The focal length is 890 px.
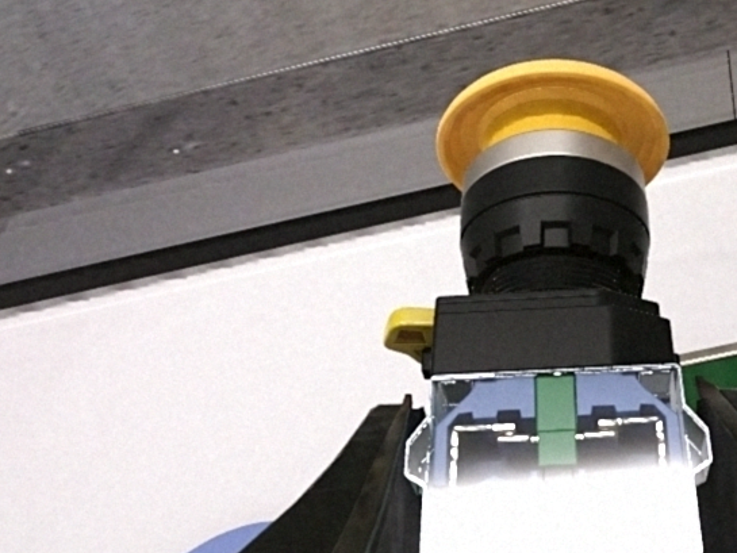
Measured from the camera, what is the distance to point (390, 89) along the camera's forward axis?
1.206 ft

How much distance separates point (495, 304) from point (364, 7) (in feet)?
0.98

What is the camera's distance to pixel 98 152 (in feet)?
1.32

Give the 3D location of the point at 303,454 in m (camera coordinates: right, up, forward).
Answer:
(-0.022, -0.065, 0.346)

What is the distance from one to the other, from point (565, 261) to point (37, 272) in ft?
1.35

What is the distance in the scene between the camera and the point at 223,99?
1.243 feet

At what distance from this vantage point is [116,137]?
15.62 inches

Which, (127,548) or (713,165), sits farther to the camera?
(713,165)

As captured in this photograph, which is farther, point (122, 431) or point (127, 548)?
point (122, 431)

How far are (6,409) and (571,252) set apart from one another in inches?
14.41

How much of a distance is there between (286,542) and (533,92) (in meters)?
0.07

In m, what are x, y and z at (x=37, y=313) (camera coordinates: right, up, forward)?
(-0.155, -0.016, 0.477)

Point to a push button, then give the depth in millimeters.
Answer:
(574, 454), 101 millimeters

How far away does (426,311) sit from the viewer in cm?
11.8

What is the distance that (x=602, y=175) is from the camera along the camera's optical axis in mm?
122

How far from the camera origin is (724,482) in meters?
0.10

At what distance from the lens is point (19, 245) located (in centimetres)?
47.4
